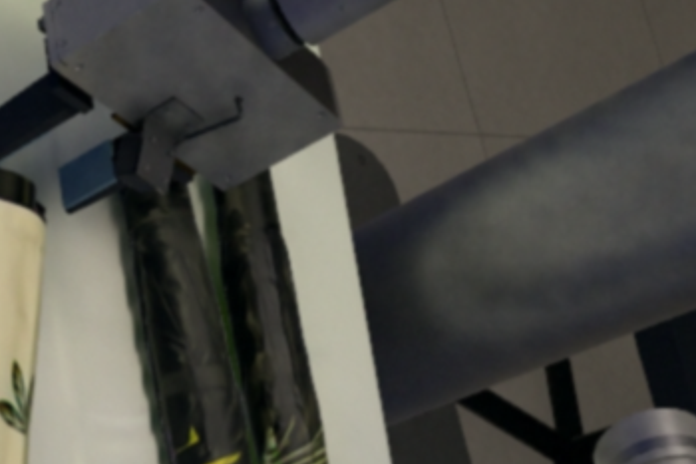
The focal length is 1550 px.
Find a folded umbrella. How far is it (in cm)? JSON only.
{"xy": [189, 397], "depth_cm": 90.5}
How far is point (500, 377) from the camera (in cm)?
114.2
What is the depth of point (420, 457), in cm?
154.6
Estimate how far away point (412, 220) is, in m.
1.132
